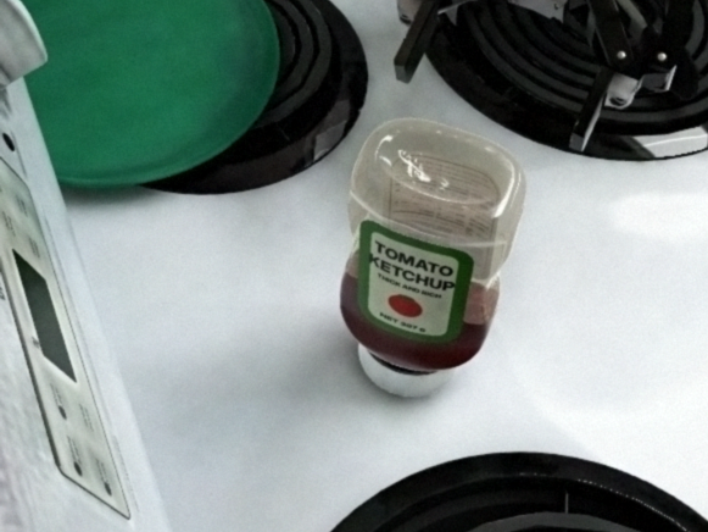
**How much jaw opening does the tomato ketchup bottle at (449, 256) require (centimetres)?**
about 6.8 cm

